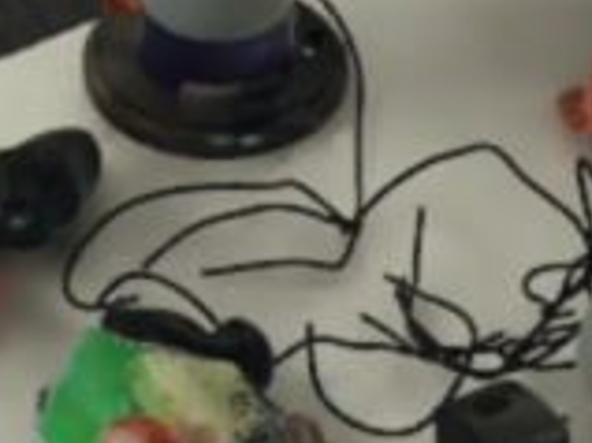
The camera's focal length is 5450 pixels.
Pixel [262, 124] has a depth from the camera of 3.25 meters.
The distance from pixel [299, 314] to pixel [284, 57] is 0.20 meters.
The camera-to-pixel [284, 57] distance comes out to 3.28 meters.
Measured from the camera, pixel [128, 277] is 3.12 meters away.
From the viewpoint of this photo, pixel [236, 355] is 3.06 meters away.
